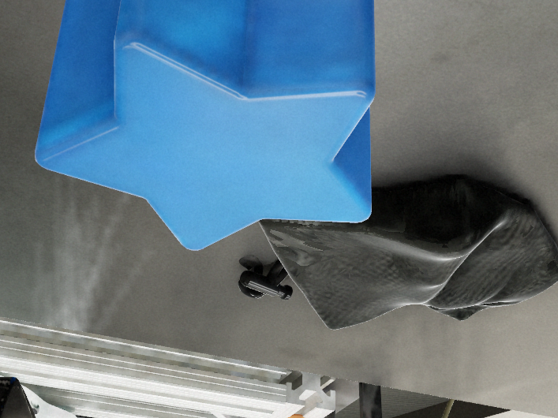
(1) Fingertips to the black cloth bag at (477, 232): how far? [centimetres] Leave out the unit.
Solution: 25.6
(2) Verify: TCP axis passes within 3 centimeters of the spot at (82, 173).
Solution: no
(3) What's the lateral misalignment of the spot at (480, 345) relative to the jaws? [centimetres]
Solution: right by 5.6
